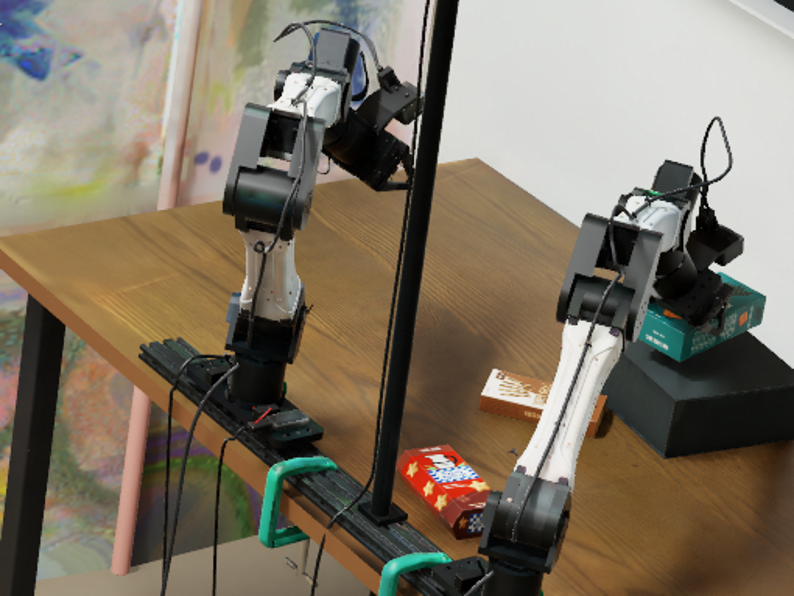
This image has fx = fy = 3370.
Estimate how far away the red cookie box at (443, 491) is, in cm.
410.0
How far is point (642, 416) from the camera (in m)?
4.16
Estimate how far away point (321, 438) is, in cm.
395.0
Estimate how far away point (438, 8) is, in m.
3.55
